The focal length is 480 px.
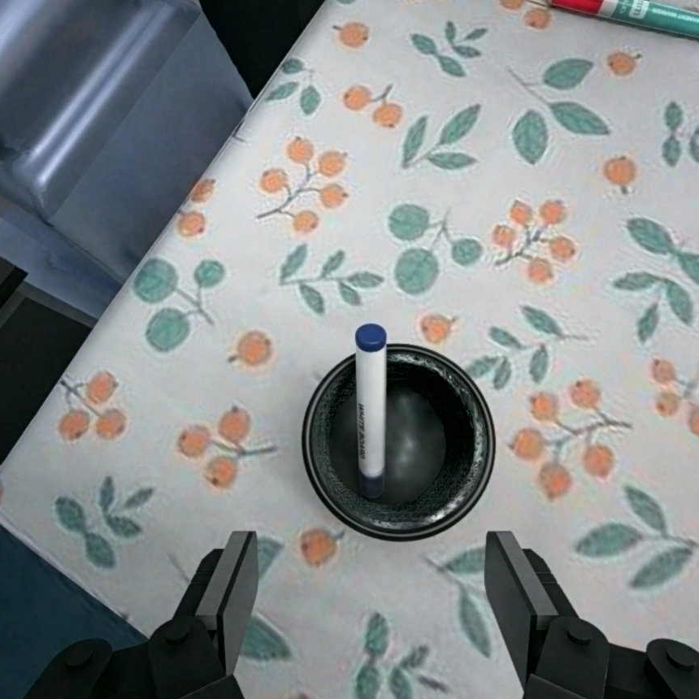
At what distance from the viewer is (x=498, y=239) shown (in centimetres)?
34.9

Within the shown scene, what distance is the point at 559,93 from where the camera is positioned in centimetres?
37.5

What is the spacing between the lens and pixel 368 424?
0.245m

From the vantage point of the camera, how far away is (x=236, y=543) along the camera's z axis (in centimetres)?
14.1

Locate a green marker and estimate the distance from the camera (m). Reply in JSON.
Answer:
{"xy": [626, 7], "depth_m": 0.376}

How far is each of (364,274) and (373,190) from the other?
6.8cm

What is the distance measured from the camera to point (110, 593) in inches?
11.90

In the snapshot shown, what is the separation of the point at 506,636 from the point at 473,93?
380mm

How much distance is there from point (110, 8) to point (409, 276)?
0.372 meters

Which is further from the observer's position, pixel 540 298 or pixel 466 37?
pixel 466 37

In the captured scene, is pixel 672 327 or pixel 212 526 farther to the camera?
pixel 672 327

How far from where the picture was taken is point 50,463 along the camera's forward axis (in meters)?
0.320

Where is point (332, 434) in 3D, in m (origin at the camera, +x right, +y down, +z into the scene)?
(-0.011, 0.056, 0.318)

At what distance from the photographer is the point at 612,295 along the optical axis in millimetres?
338

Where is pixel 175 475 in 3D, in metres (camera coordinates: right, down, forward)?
(-0.114, 0.083, 0.317)

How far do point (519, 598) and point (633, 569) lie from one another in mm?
237

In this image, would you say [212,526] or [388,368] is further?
[212,526]

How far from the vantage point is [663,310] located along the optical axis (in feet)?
1.099
